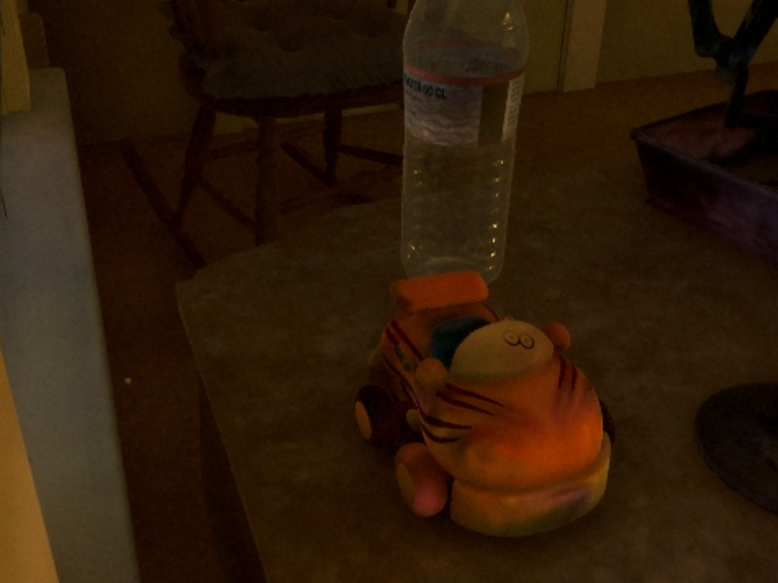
The range from the camera to the water bottle located at (483, 23) is 17 inches.
The camera sees the rocking chair located at (272, 107) at a depth of 50 inches.
Along the camera's viewing axis, the chair cushion is 54 inches out.
The distance separating the water bottle located at (483, 23) and the orange toy located at (533, 424) is roughly 8 inches.
The orange toy has a width of 5 inches.
